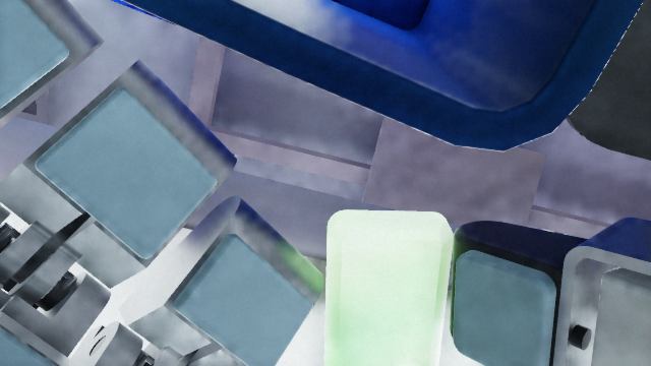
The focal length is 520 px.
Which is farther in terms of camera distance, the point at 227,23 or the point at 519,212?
the point at 519,212

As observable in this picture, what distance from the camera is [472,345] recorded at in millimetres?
99

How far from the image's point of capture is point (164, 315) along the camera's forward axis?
3.43 inches

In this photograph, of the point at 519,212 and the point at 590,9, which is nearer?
the point at 590,9

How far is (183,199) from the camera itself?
8.6 cm

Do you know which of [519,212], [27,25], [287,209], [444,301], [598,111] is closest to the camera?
[27,25]

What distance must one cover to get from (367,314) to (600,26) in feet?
0.605

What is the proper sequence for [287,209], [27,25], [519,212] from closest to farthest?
[27,25] < [287,209] < [519,212]

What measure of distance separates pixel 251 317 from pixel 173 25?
809 millimetres

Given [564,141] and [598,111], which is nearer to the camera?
[598,111]

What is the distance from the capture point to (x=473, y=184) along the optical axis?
0.864 meters

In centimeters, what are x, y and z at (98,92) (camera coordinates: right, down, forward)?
(-37.4, -15.0, 85.6)

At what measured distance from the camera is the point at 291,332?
9.6cm

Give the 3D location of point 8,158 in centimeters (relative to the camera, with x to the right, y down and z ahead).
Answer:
(-7.4, -0.6, 12.2)

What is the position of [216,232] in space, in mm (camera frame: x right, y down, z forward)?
(-20, 9, 94)

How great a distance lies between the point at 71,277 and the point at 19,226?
0.131 feet

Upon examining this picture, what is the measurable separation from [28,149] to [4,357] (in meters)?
0.075

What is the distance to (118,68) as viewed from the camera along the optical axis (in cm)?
84.2

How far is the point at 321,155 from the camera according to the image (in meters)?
0.868

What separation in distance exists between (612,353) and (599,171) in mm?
933

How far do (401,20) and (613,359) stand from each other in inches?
18.54

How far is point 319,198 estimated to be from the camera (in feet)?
0.489

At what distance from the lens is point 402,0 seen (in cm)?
50.7
